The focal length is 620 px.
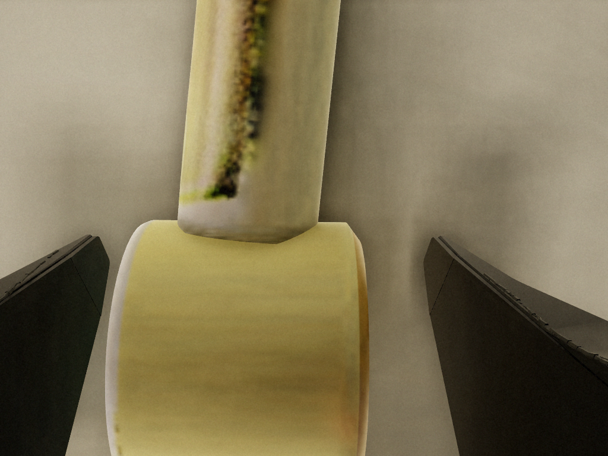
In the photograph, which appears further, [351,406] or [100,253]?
[100,253]

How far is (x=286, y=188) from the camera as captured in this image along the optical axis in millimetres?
127

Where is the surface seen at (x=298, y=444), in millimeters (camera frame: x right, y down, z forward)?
(-1, 40, 116)

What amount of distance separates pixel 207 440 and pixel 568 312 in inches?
2.65

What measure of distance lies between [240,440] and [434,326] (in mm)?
53

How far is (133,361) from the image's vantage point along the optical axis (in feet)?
0.374

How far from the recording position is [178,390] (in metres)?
0.114

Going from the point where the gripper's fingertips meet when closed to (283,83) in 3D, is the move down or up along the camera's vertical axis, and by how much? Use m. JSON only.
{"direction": "up", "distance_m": 0.029}

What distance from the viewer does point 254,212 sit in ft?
0.411

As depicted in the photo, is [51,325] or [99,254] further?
[99,254]

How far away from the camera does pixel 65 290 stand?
0.123 metres

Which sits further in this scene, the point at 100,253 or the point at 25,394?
the point at 100,253

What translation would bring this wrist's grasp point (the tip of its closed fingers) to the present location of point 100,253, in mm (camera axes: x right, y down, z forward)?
(-38, 5, 2)

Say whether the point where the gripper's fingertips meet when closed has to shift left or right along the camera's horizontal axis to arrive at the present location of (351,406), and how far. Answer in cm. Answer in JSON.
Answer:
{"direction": "right", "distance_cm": 1.8}

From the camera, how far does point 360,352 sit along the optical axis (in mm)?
116

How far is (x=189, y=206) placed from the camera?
130 millimetres

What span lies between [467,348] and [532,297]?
0.92 inches

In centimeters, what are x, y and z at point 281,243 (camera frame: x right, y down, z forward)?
(-0.5, 0.3, 12.8)

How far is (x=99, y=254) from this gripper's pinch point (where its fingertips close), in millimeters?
39

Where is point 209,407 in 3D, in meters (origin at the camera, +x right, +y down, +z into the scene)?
(-0.017, 0.033, 0.114)

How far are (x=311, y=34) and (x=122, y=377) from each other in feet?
0.249

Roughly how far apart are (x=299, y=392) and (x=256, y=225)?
3.4cm

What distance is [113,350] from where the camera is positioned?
0.375 feet

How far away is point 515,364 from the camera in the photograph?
98mm
